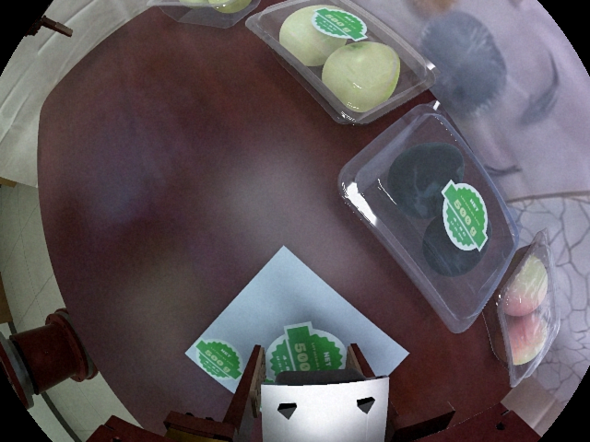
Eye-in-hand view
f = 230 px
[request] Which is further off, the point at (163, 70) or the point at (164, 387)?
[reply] The point at (163, 70).
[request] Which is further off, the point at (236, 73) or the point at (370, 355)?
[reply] The point at (236, 73).
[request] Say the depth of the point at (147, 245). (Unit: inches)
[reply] 8.0 in.
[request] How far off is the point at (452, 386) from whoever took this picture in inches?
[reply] 7.5 in.
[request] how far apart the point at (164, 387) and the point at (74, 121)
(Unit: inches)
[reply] 16.4 in.
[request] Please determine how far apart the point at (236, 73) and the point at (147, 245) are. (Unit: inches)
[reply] 8.7 in.
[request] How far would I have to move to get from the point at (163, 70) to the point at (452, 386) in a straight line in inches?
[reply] 22.7 in.
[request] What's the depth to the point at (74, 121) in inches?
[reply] 8.5 in.
